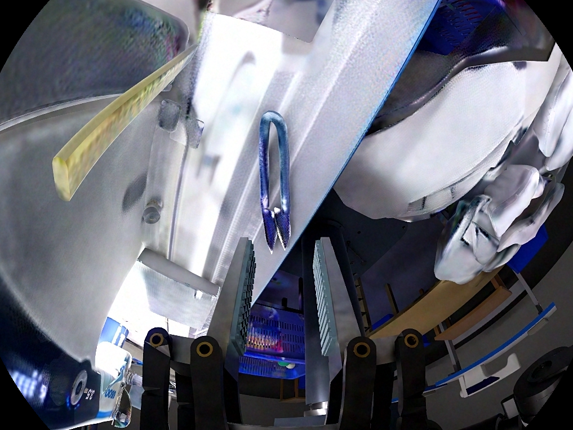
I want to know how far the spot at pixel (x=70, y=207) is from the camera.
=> That's 7.0 centimeters.
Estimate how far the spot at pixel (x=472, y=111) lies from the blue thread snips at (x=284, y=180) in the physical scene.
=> About 29.8 centimeters apart.
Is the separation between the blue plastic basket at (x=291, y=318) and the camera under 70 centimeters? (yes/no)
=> No.
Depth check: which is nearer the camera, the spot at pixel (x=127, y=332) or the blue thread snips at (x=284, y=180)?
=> The blue thread snips at (x=284, y=180) is the nearer one.
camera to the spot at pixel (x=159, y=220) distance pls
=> Close to 19.6 centimeters.
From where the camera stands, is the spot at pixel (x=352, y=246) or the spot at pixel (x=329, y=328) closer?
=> Looks like the spot at pixel (x=329, y=328).
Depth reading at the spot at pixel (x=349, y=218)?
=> 76.7 centimeters from the camera.
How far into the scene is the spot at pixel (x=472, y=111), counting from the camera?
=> 21.0 centimeters, roughly.
